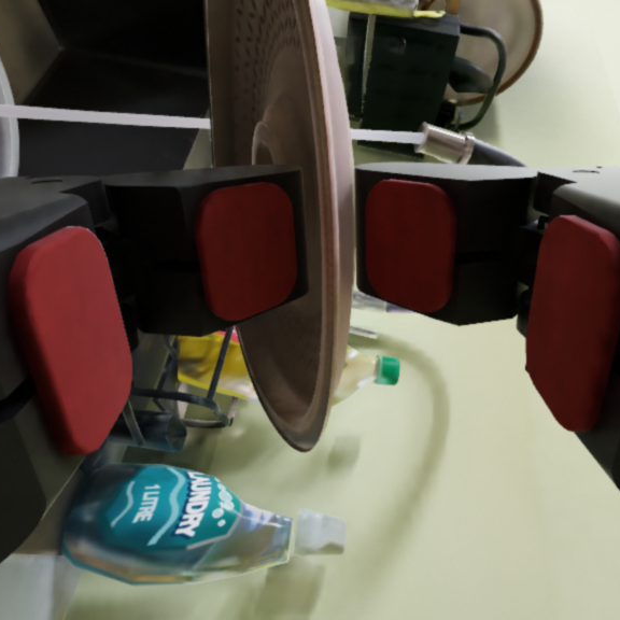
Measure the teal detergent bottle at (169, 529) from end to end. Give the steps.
Physical span ~ 20.5 cm
Opposite edges: (72, 510), (290, 553)
Apparent span = sqrt((290 - 72)**2 + (553 - 510)**2) = 222 px
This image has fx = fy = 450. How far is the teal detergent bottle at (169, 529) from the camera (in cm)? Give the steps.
Depth = focal length * physical span / apparent span = 450 * 20.5 / 222 = 41.6 cm
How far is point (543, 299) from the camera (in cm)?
8.5
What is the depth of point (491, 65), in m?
0.777
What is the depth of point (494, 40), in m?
0.668
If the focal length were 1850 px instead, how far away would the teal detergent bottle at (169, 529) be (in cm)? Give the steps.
Depth = focal length * physical span / apparent span = 1850 * 20.5 / 222 = 170.8 cm
